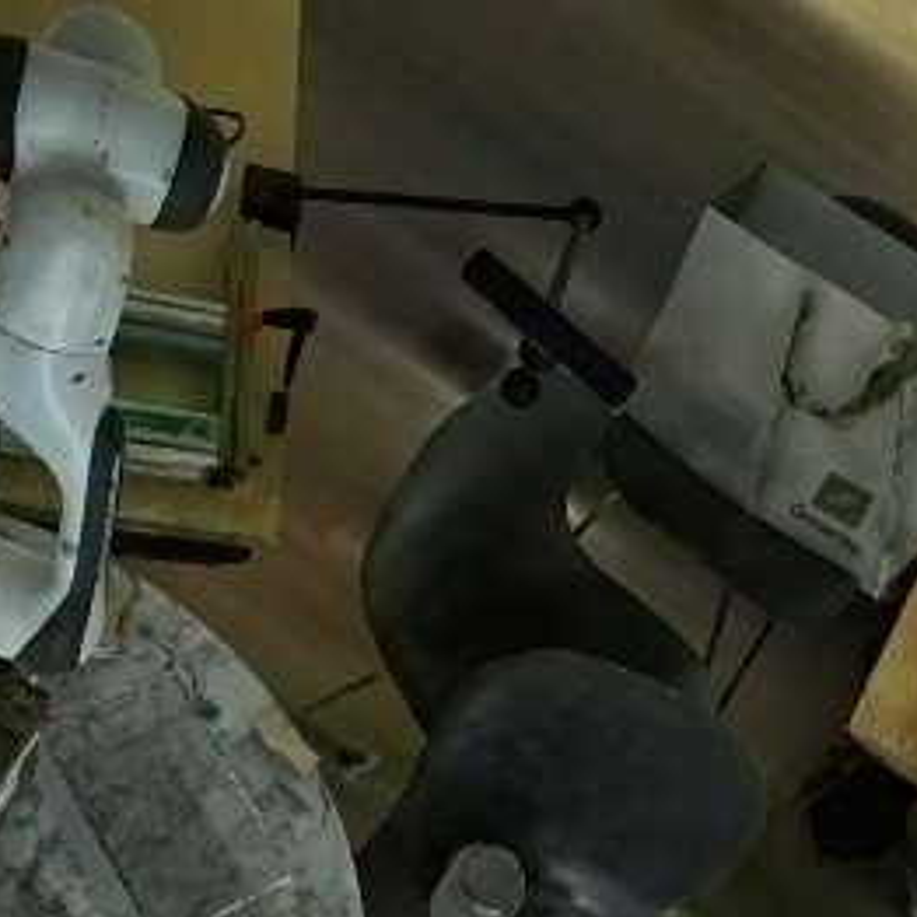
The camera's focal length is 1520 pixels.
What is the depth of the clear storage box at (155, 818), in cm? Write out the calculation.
Physical size ≈ 17.9 cm
Edge pixels: (80, 861), (237, 773)
Size in the image = sqrt((237 - 80)^2 + (861 - 773)^2) = 180 px
Depth = focal length * physical size / size in the image = 1520 * 17.9 / 180 = 151.2 cm
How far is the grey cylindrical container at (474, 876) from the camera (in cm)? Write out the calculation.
Physical size ≈ 12.8 cm
Edge pixels: (431, 912), (521, 867)
Size in the image = sqrt((521 - 431)^2 + (912 - 867)^2) = 101 px
Depth = focal length * physical size / size in the image = 1520 * 12.8 / 101 = 192.6 cm
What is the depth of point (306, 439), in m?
2.825
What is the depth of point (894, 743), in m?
2.314
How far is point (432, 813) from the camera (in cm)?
201.0
